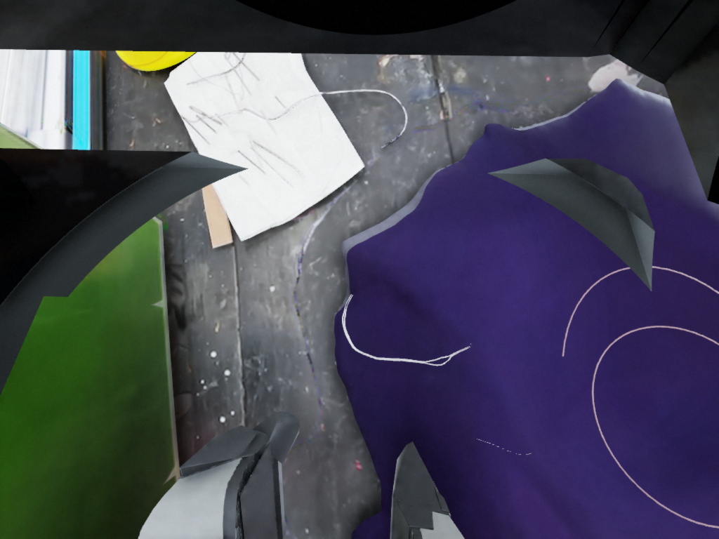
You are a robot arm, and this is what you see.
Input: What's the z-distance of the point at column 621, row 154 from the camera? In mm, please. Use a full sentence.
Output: The distance from the camera to the point at column 621, row 154 is 142 millimeters.
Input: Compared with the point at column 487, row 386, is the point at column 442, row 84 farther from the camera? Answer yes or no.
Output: Yes
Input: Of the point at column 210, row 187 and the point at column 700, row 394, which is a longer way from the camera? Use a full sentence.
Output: Of the point at column 210, row 187 and the point at column 700, row 394, the more distant from the viewpoint is the point at column 210, row 187.
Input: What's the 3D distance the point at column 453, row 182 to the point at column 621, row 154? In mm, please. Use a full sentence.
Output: The distance from the point at column 453, row 182 to the point at column 621, row 154 is 61 millimeters.
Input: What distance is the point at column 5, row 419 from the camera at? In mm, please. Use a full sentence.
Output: The point at column 5, row 419 is at a depth of 87 millimeters.
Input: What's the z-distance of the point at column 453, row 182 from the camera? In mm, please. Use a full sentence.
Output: Relative to the camera, the point at column 453, row 182 sits at a depth of 156 millimeters.
